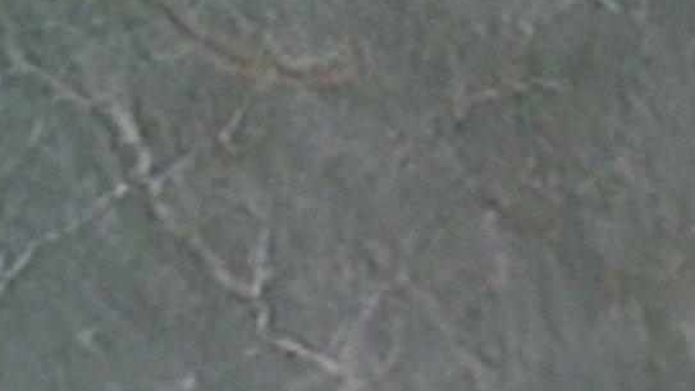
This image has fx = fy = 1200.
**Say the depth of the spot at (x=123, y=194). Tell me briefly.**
0.120 meters.

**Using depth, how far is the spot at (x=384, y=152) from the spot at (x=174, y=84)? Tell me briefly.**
Just about 0.023 meters.

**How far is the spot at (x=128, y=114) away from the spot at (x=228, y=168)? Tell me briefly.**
About 0.012 meters.

